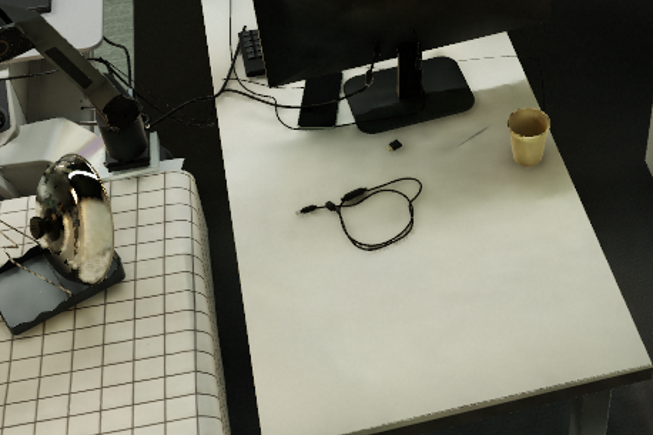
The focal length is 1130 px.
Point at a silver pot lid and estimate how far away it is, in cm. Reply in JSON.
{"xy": [74, 190], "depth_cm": 175.3}
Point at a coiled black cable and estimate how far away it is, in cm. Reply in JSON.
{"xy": [350, 197], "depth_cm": 197.1}
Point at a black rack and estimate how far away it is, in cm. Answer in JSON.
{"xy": [24, 298], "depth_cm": 183.1}
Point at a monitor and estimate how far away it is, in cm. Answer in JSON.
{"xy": [324, 23], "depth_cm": 198.4}
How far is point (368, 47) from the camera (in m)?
2.06
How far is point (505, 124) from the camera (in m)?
2.11
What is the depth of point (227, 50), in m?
2.28
